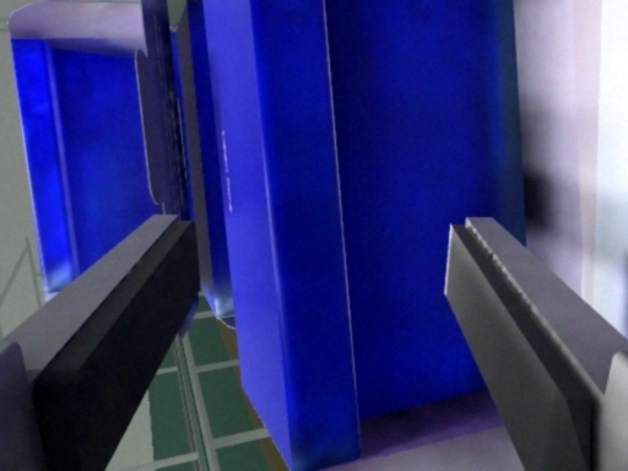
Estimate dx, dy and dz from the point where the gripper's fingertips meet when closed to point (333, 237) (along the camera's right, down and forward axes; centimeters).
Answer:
(0.3, -0.3, 1.5)

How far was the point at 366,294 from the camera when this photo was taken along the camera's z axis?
124 mm

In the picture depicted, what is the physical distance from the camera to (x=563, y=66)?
121 millimetres

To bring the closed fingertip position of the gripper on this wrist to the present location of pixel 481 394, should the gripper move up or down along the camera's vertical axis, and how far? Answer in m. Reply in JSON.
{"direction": "down", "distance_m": 0.037}

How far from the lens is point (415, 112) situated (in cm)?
12.5

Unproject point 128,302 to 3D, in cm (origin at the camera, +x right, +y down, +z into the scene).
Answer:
(-2.0, 0.7, 5.9)

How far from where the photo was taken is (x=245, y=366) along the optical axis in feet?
0.474

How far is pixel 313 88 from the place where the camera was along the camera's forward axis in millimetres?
100

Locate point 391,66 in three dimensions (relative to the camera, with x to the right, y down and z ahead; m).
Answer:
(0.018, -0.039, 0.123)

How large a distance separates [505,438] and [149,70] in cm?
12.8

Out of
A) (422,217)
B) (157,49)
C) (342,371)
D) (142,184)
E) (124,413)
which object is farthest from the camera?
(142,184)

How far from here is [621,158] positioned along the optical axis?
0.109 metres

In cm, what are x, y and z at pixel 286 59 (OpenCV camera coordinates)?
(-0.5, -3.2, 9.8)

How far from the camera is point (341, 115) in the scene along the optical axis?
0.119 meters

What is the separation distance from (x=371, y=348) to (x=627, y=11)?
87 millimetres

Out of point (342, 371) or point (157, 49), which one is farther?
point (157, 49)

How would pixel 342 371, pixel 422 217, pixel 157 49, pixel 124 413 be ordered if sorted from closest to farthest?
pixel 124 413 < pixel 342 371 < pixel 422 217 < pixel 157 49

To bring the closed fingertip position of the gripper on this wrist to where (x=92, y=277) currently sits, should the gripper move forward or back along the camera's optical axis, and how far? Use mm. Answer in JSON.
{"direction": "back", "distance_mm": 24}

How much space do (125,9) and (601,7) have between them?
203 millimetres

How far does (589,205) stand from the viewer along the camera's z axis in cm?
11.8

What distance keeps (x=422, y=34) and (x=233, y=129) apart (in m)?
0.049

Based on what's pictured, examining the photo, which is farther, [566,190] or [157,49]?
[157,49]

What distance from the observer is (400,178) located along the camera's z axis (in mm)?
125

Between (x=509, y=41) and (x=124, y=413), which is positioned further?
(x=509, y=41)

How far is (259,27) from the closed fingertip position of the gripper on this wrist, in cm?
4.3

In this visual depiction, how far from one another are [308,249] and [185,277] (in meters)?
0.028
